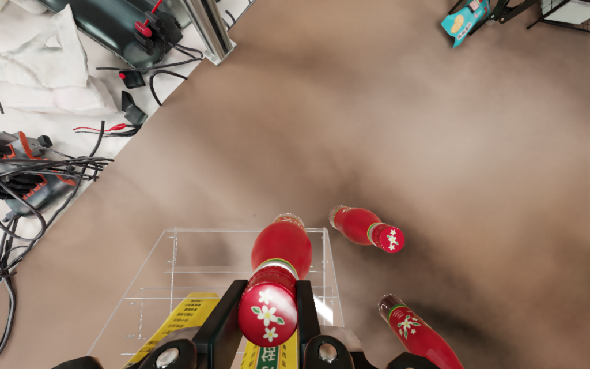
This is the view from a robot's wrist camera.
How far is the red bottle near x=411, y=335 from the end of the gripper fingers, in mm?
Answer: 303 millimeters
